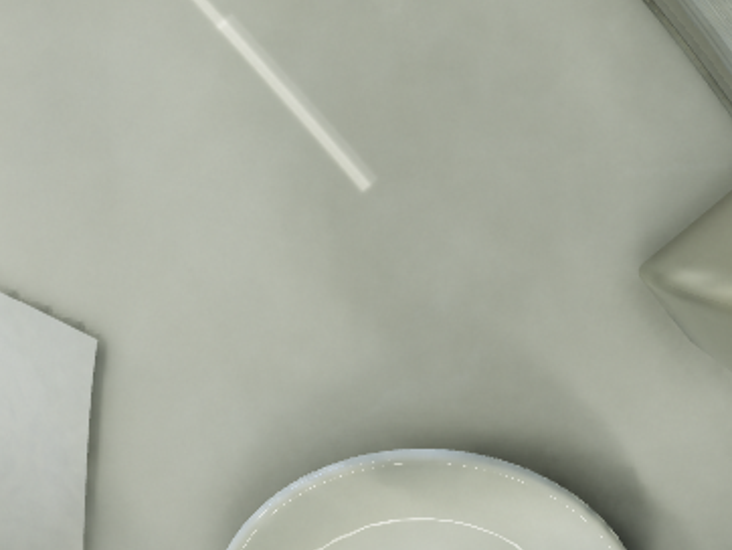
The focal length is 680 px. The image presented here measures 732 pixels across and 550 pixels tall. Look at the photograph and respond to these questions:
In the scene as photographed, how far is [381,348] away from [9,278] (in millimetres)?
112

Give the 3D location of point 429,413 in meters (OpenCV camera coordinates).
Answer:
(0.016, 0.036, 0.172)

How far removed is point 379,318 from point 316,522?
0.054m

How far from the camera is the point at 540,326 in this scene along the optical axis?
6.57 inches

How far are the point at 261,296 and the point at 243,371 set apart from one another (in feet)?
0.067

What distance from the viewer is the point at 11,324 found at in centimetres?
18.2

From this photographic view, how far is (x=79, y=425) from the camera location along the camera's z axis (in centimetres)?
18.2

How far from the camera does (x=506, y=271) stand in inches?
6.57

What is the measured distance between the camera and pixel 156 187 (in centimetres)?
17.6

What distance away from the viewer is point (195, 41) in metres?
0.172

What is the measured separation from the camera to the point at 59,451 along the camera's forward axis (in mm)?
184

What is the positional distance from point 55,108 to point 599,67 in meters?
0.146

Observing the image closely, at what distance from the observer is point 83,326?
182mm

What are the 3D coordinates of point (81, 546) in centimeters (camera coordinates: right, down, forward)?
(-9.0, 8.0, 18.6)

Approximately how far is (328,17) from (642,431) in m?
0.135

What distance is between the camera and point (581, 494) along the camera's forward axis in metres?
0.169

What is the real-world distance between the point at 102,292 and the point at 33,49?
0.075m

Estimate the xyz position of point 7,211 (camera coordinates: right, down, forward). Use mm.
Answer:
(-105, -22, 182)
